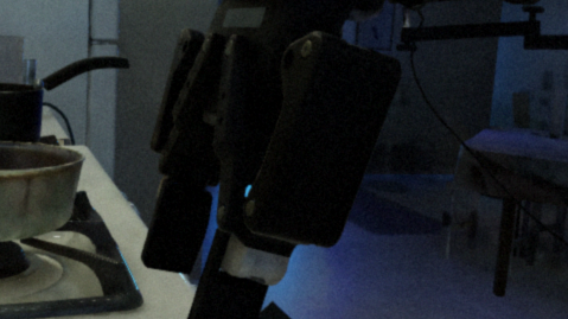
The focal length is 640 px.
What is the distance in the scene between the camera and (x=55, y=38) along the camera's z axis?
1730 millimetres

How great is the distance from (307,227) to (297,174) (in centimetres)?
1.6

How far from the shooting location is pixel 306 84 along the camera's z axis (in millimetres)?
172

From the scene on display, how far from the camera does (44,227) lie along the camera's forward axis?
1.630 feet

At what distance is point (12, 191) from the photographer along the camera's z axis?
0.46 m

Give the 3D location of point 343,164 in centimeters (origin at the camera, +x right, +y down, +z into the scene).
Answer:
(1.6, 0.1, 18.2)

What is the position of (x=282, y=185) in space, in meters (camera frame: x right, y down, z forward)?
(-0.001, 0.007, 0.176)

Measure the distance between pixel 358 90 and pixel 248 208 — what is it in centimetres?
4.5

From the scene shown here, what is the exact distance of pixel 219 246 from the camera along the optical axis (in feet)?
0.67

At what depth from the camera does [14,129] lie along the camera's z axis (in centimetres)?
83.5

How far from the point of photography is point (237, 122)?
205mm

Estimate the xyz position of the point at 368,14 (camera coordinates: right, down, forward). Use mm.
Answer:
(29, -52, 230)

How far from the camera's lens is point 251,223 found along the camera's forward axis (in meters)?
0.18

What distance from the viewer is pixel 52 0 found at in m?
1.71
